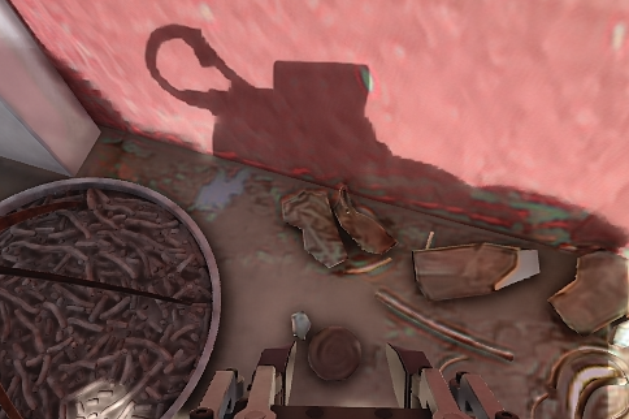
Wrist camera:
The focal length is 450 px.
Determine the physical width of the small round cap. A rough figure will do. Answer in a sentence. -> To fit around the small round cap, the fingers should spread 1 inch.
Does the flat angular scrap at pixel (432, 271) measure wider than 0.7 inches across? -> yes
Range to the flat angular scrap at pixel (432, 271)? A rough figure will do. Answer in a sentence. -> The photo places the flat angular scrap at pixel (432, 271) at a depth of 10 inches.
